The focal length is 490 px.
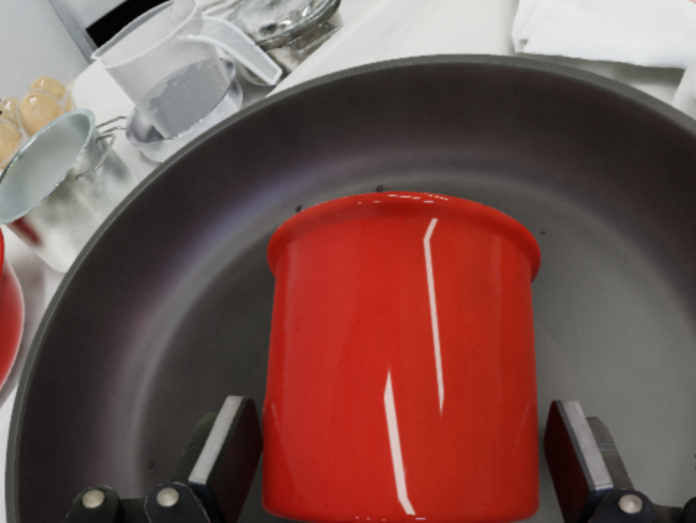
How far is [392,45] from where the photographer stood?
12.91 inches

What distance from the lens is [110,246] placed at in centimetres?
22.2

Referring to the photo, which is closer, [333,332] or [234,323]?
[333,332]

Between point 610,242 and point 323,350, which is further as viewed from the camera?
point 610,242

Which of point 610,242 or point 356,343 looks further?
point 610,242

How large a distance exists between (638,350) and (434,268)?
0.341ft

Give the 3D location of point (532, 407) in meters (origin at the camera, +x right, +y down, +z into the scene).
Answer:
(0.047, 0.040, 0.120)

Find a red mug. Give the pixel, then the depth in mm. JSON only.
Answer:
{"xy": [409, 338], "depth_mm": 112}

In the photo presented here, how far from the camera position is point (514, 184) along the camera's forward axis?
22.1cm

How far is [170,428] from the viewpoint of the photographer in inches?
8.34

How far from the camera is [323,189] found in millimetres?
255

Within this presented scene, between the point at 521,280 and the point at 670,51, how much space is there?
191 millimetres

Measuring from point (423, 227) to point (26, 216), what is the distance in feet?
0.840

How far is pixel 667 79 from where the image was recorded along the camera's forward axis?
23.2 centimetres

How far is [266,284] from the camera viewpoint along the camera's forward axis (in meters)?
0.239

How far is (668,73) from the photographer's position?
234 millimetres

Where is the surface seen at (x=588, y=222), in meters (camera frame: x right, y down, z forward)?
(0.105, -0.016, 0.198)

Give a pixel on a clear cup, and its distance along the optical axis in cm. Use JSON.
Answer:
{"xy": [160, 58], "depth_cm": 27.7}

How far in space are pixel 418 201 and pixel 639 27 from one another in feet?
0.771
